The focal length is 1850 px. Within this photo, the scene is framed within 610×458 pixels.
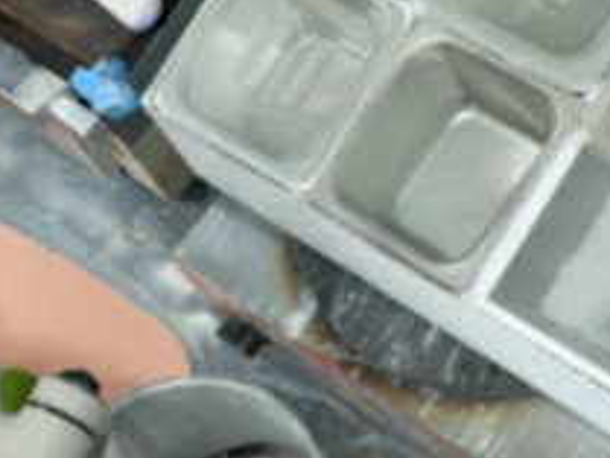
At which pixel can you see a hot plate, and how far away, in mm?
(322, 316), 1571 mm

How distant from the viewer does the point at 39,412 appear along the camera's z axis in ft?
4.294

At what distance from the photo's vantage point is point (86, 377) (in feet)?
5.088

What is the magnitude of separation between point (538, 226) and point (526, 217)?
0.498 feet

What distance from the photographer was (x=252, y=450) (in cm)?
165.7

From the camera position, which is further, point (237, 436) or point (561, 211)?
point (237, 436)

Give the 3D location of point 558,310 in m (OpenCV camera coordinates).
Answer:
(0.205, 0.066, 1.500)

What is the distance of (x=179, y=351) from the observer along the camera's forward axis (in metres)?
1.731

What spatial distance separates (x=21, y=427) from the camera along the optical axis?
1.306 meters

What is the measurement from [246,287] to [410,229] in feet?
0.542

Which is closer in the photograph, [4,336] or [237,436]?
[237,436]

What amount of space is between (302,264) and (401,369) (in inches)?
5.34

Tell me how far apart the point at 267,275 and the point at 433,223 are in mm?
167

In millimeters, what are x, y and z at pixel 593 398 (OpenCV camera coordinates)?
(213, 125, 1366)

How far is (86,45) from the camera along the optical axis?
64.44 inches

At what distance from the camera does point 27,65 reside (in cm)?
162.4

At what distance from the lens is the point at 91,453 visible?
4.472ft

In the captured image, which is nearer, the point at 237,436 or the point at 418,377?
the point at 418,377
